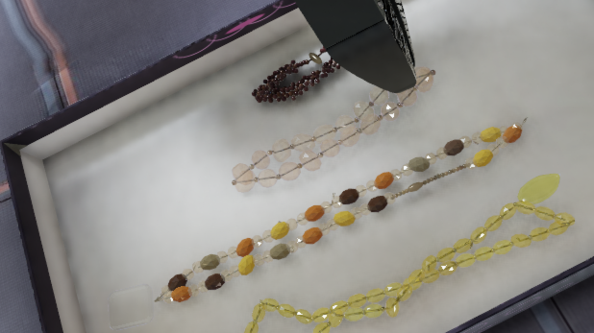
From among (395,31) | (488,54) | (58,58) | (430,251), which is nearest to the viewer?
(395,31)

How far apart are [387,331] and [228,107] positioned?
0.15 m

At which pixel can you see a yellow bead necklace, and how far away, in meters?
(334, 315), 0.272 meters

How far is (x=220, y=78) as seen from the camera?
35.4 cm

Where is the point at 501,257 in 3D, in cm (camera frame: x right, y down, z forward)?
(8.8, 3.9, 27.4)

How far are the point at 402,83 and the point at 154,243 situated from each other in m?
0.14

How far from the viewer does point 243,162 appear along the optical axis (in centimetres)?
32.6

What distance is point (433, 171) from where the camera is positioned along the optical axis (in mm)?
299

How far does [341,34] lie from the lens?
0.25 metres

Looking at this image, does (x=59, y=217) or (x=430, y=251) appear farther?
(x=59, y=217)

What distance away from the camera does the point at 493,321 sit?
24.9 cm

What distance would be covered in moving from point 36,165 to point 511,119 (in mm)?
247

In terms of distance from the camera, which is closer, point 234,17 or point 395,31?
point 395,31

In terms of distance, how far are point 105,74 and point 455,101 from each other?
0.20 m

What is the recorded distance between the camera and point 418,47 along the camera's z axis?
0.33 m

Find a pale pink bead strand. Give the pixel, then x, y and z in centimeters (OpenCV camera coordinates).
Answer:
(327, 139), at (1.5, -1.3, 30.7)

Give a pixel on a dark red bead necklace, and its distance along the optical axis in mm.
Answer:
(259, 96), 336 mm

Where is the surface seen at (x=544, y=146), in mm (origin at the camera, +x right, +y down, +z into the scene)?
(113, -9, 292)

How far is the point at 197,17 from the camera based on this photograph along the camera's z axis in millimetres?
380

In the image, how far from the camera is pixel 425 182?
0.29 m
